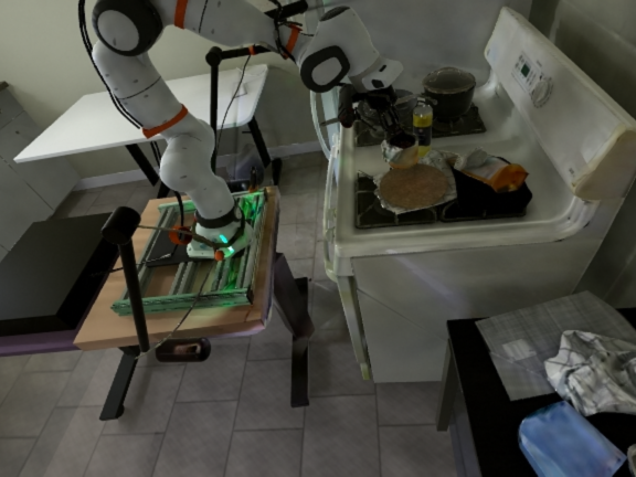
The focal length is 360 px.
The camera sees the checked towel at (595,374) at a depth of 693 millimetres.
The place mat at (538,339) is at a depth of 802 millimetres.
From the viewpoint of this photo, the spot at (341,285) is 1035 millimetres away.
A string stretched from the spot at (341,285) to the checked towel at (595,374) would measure 614 millimetres.
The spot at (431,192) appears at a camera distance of 924 millimetres.
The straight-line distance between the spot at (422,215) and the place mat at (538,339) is 405 millimetres.
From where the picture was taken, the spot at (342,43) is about 775 millimetres away.
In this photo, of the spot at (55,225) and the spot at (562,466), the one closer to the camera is the spot at (562,466).
